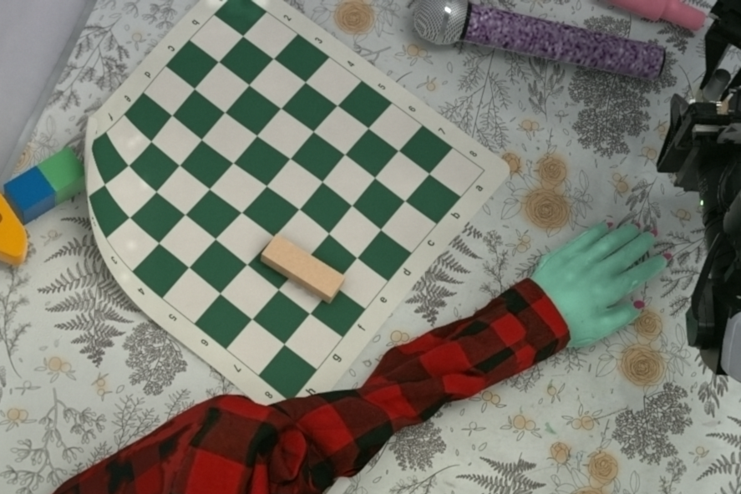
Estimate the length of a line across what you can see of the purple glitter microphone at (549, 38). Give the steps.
Real size ≈ 24.5 cm
Endpoints: (414, 15), (665, 58)
Size in the image = sqrt((665 - 414)^2 + (58 - 15)^2) = 255 px
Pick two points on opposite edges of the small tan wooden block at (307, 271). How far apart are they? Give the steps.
Real size ≈ 7.6 cm
Endpoints: (267, 246), (338, 290)
Size in the image = sqrt((338 - 267)^2 + (290 - 246)^2) = 84 px
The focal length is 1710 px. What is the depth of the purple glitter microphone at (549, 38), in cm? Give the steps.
Distance = focal length * real size / size in the image = 1710 * 24.5 / 255 = 164.3 cm
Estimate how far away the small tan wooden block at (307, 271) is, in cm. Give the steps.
Distance = focal length * real size / size in the image = 1710 * 7.6 / 84 = 154.7 cm
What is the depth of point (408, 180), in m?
1.60
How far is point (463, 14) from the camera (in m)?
1.62
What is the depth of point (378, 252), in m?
1.57
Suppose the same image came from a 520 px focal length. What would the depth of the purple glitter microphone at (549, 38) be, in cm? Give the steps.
Distance = focal length * real size / size in the image = 520 * 24.5 / 255 = 50.0 cm
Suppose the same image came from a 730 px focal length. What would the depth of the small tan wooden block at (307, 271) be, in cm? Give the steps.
Distance = focal length * real size / size in the image = 730 * 7.6 / 84 = 66.0 cm
